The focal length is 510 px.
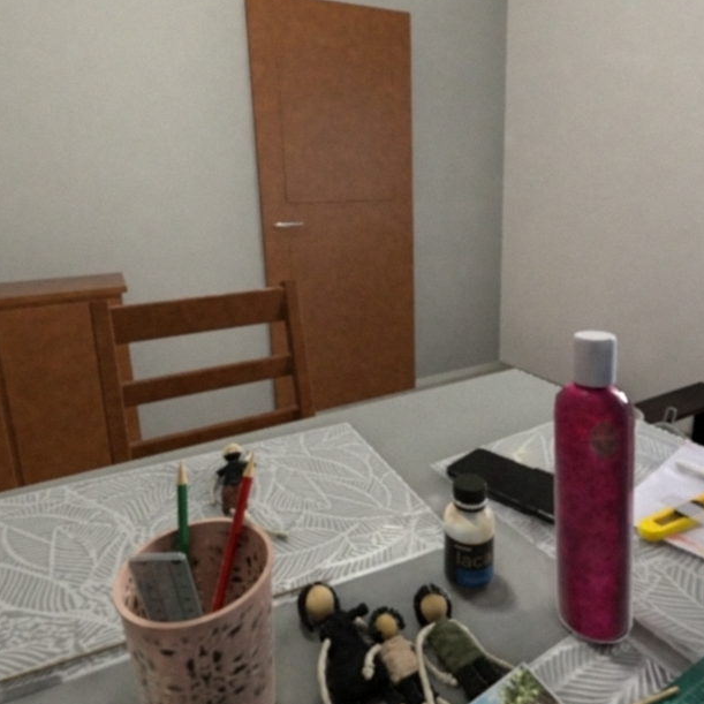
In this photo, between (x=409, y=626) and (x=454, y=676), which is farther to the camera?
(x=409, y=626)

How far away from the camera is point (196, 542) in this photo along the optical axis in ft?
1.206

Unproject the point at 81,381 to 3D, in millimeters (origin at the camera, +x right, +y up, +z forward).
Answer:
(-960, -102, 1837)

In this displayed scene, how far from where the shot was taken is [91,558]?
52.1cm

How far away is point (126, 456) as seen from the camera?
928 mm

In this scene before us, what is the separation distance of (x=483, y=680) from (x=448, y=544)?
0.103 m

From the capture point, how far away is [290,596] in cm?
46.1

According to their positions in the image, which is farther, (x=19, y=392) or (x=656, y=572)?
(x=19, y=392)

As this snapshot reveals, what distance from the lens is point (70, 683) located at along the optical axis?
0.394 meters

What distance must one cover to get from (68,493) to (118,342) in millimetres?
355

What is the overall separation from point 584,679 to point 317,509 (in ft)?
0.959

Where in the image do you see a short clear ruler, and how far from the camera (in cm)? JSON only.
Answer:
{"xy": [158, 574], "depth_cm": 27.2}

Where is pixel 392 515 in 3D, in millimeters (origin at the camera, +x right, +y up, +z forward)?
(44, -174, 561)

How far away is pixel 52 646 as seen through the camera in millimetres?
424

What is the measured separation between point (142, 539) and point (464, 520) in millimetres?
332

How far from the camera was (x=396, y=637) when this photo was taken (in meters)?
0.393

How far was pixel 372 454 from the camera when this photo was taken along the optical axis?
2.257ft

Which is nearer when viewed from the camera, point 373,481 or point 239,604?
point 239,604
